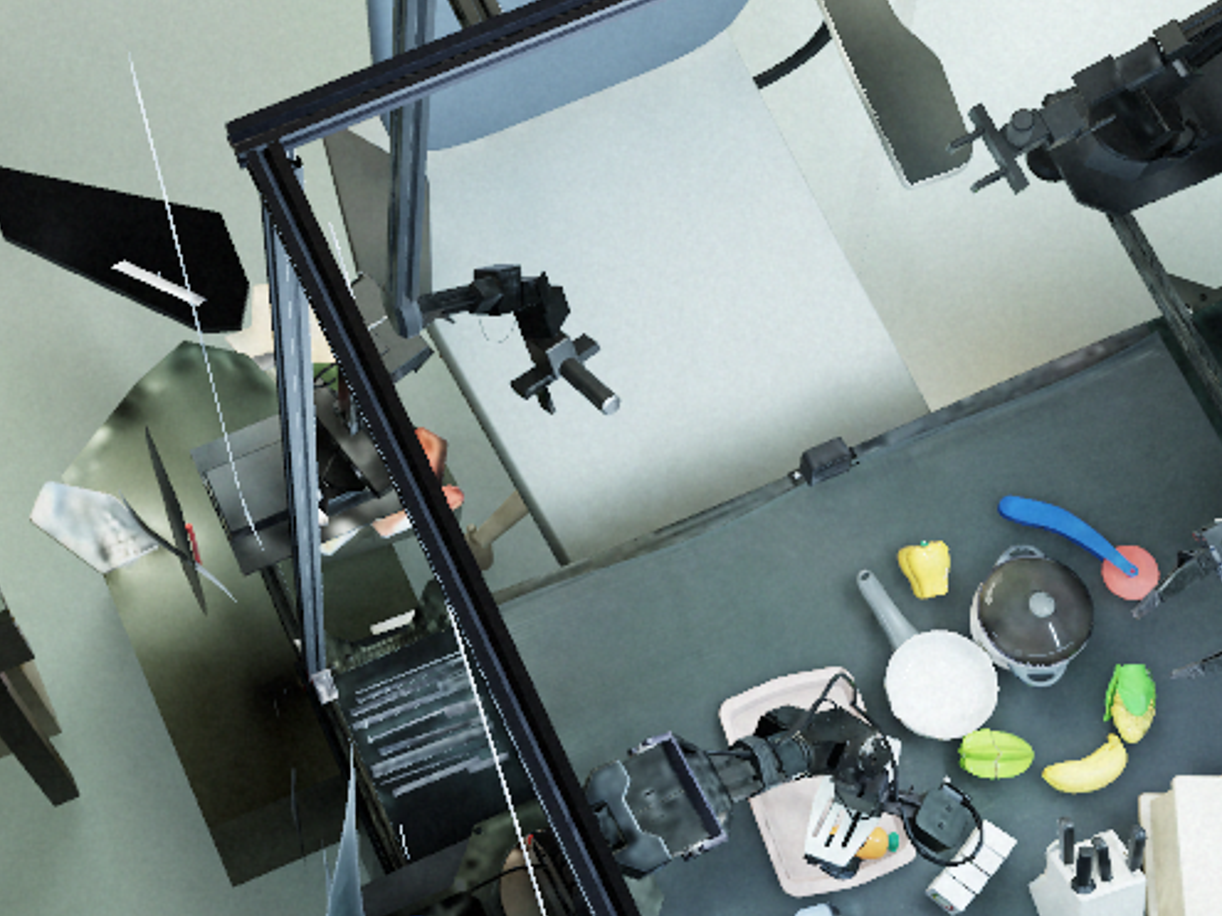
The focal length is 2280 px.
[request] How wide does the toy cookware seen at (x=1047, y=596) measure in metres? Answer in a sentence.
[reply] A gripper closing on the toy cookware seen at (x=1047, y=596) needs an opening of about 0.12 m.
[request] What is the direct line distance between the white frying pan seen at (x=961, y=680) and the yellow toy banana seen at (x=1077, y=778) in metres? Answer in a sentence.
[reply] The 3D distance between the white frying pan seen at (x=961, y=680) and the yellow toy banana seen at (x=1077, y=778) comes to 0.15 m.
